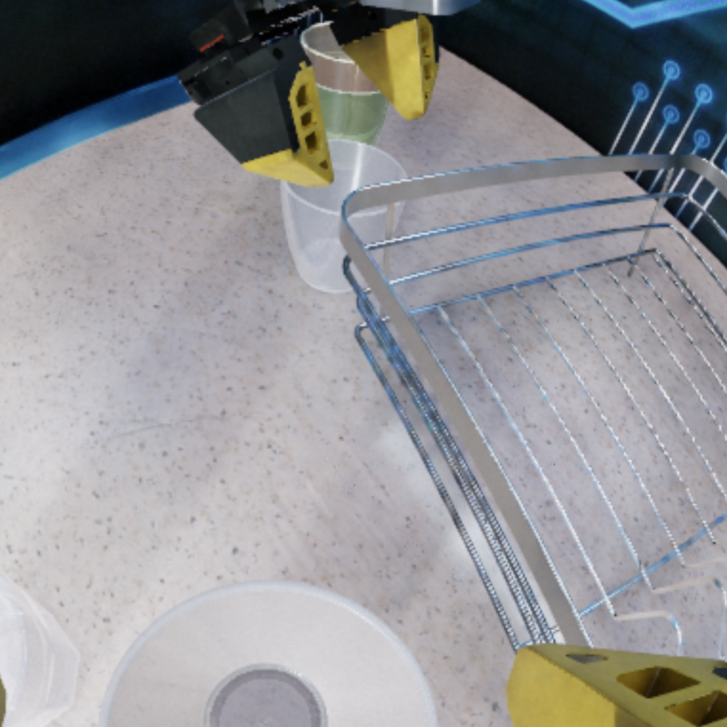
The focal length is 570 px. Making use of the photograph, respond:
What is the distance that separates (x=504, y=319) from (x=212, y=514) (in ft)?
0.754

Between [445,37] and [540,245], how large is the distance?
1.374 feet

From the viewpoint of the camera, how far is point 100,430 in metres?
0.291

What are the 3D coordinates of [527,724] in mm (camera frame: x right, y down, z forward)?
(31, 60, 82)

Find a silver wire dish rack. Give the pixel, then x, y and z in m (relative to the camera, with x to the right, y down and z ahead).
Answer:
[437,378], at (0.028, 0.005, 0.211)

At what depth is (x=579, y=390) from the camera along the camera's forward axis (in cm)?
35.9

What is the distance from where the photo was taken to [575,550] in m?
0.297

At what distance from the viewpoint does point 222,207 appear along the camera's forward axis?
1.325 feet

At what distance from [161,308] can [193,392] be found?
0.223 ft

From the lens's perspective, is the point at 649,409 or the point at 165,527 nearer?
the point at 165,527

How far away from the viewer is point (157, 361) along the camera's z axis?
32.1 centimetres

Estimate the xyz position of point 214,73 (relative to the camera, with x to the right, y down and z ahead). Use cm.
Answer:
(-6.3, -13.7, 23.6)

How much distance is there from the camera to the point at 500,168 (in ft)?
0.950

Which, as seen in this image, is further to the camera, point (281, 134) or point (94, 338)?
point (94, 338)

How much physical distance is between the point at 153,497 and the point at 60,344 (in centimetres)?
12.3

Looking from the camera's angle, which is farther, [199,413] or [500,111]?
[500,111]

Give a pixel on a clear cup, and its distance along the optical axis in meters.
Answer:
(203, 706), 0.209 meters

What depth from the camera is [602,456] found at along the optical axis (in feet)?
1.096

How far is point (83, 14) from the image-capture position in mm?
411
